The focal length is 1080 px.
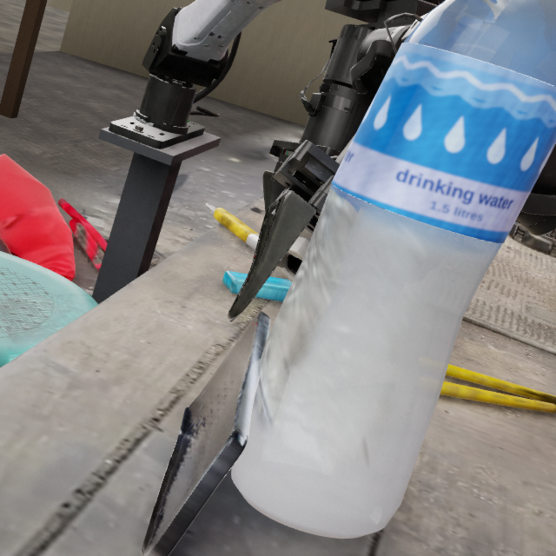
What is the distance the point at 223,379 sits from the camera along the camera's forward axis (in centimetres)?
58.9

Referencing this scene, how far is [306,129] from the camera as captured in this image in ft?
2.882

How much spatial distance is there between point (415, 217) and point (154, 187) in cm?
93.2

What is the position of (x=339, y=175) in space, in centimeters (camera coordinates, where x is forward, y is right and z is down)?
(50.9, 2.9, -4.8)

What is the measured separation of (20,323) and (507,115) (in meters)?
0.695

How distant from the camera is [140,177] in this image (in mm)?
1382

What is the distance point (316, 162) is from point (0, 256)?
0.703 meters

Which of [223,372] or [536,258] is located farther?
[536,258]

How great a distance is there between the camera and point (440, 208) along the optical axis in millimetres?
479

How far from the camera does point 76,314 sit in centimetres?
112.2

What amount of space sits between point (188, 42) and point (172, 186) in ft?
0.736

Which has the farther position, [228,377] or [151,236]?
[151,236]

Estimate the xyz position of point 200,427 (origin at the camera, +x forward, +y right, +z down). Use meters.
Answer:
(0.559, -0.040, 0.078)

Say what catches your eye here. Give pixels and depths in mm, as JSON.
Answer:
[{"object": "yellow handled pliers", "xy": [464, 391], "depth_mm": 804}, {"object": "yellow handled scraping knife", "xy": [252, 241], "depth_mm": 1011}, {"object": "clear water bottle", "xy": [393, 307], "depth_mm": 491}]

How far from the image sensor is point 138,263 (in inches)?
55.48

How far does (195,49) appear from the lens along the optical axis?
1274mm

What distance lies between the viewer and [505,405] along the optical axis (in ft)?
2.698

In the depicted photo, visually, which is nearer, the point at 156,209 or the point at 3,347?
the point at 3,347
